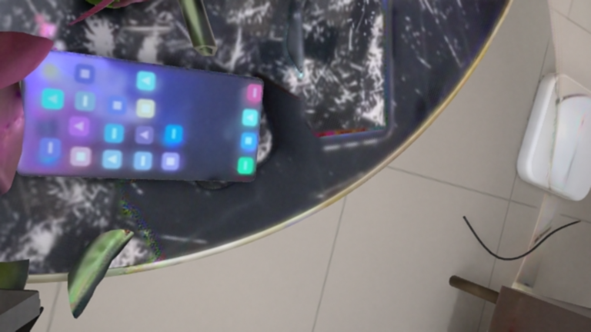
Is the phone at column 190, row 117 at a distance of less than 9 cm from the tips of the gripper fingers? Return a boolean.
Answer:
false
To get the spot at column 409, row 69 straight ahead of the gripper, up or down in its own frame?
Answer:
up
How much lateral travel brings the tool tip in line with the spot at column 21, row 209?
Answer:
left by 8.5 cm
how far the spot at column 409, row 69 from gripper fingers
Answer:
roughly 31.9 cm
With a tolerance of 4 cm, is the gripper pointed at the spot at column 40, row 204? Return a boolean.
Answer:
false
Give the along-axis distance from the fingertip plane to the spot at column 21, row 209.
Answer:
roughly 13.0 cm
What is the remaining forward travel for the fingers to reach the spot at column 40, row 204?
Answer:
roughly 13.5 cm
